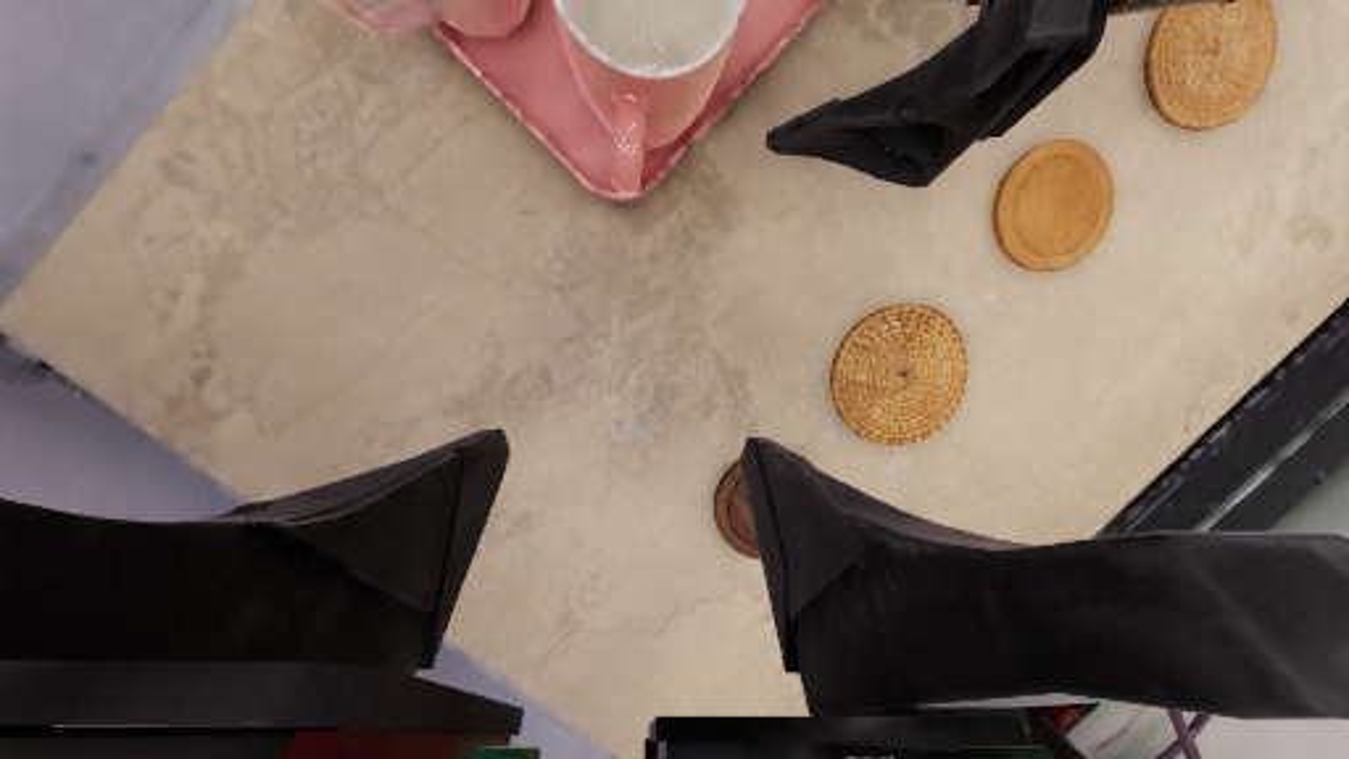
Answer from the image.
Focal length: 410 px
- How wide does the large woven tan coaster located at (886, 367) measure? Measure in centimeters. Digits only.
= 10.8
